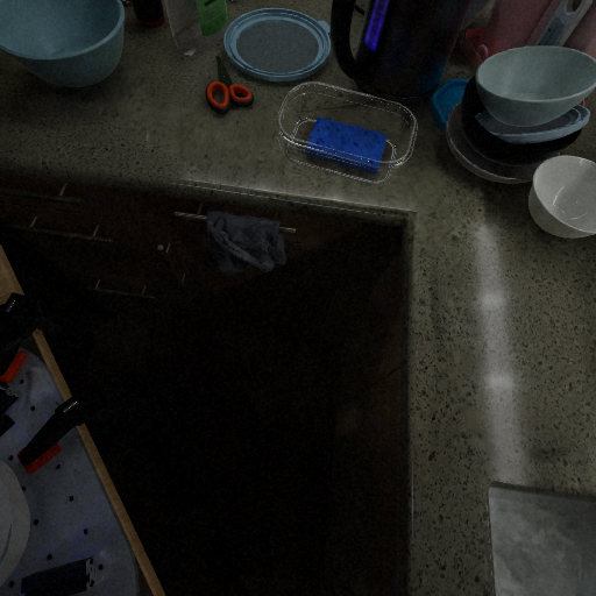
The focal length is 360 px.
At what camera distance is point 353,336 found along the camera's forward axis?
1.034 m

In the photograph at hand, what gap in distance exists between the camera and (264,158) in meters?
0.556

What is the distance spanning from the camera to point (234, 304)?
40.56 inches

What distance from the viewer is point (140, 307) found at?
3.818ft

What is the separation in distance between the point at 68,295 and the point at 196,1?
0.813 m

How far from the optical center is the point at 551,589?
19.49 inches

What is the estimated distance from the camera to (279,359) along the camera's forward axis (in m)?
1.296

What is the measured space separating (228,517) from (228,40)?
3.966 feet

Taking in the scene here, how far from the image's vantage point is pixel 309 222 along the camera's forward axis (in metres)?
0.629

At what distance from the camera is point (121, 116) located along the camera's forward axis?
57.4 cm

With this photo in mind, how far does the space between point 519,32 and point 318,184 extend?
1.382 ft

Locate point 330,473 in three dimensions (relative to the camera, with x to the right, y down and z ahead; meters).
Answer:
(0.102, 0.557, 1.161)

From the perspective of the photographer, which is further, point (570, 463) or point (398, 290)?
point (398, 290)

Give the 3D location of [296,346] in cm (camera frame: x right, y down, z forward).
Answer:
(-0.6, 17.5, 131.8)

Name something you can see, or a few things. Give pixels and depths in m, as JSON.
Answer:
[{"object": "light blue round lid", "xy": [264, 36], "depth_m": 0.661}, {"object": "bowl", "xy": [513, 76], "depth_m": 0.551}, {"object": "drawer", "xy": [101, 254], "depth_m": 0.844}, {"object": "clear container", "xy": [347, 106], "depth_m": 0.560}, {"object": "dish cloth", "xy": [250, 238], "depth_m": 0.602}]

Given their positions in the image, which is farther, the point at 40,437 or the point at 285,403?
the point at 285,403

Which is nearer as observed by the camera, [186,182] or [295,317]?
[186,182]

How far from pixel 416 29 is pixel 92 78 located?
491 mm
